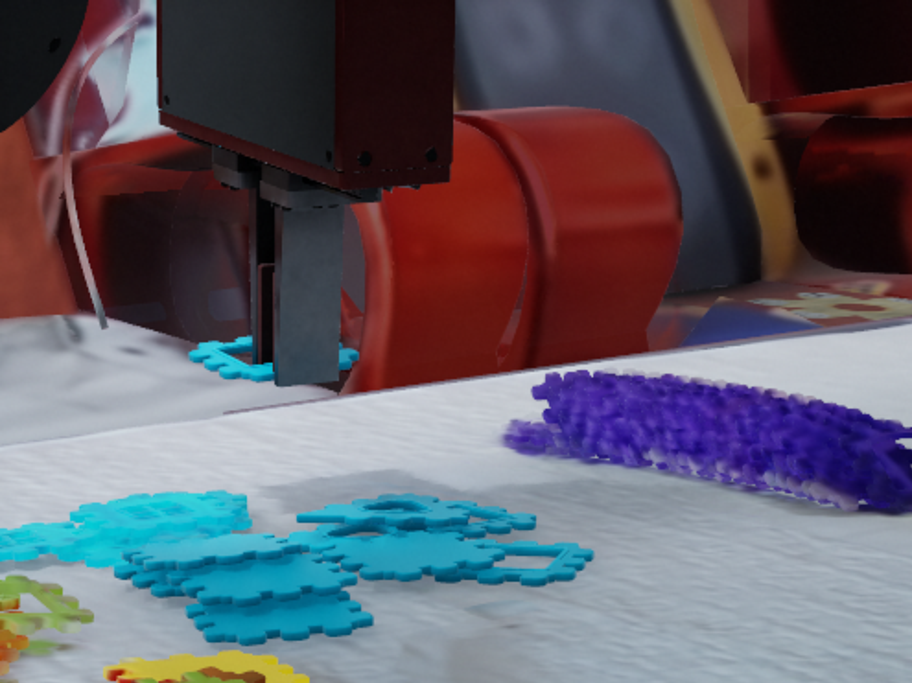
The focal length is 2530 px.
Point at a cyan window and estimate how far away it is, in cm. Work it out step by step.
Location: (111, 523)
Endpoints: (85, 524), (224, 504)
Apparent span = sqrt((224 - 85)^2 + (524 - 504)^2) = 140 px
Actual span ≈ 5.6 cm
Distance from the camera = focal length * actual span / apparent span = 2530 * 5.6 / 140 = 101.2 cm
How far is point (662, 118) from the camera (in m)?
2.429
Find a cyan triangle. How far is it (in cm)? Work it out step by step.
Location: (430, 518)
Endpoints: (324, 509), (462, 509)
Apparent span = 462 - 324 = 138 px
Actual span ≈ 5.2 cm
Distance from the camera = focal length * actual span / apparent span = 2530 * 5.2 / 138 = 95.3 cm
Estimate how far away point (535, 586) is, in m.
0.878
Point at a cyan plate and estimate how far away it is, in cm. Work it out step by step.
Location: (196, 551)
Endpoints: (128, 561), (296, 541)
Apparent span = sqrt((296 - 128)^2 + (561 - 541)^2) = 169 px
Actual span ≈ 5.8 cm
Distance from the camera = focal length * actual span / apparent span = 2530 * 5.8 / 169 = 86.8 cm
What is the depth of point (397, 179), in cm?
86.2
